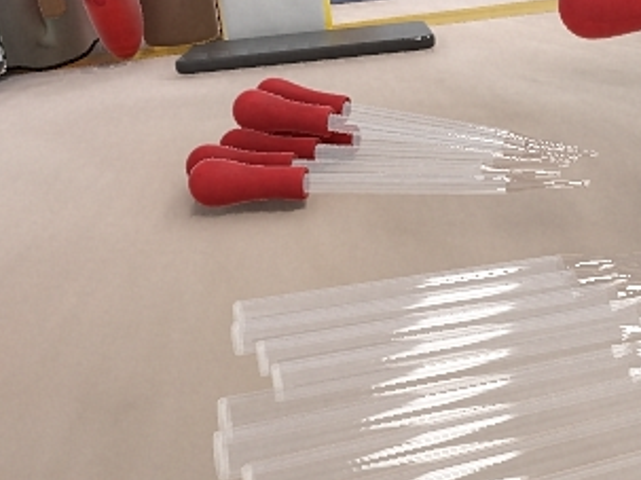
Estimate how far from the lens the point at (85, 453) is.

roughly 132 mm

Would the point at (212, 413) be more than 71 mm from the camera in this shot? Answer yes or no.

yes

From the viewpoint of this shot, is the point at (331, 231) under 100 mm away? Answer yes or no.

no

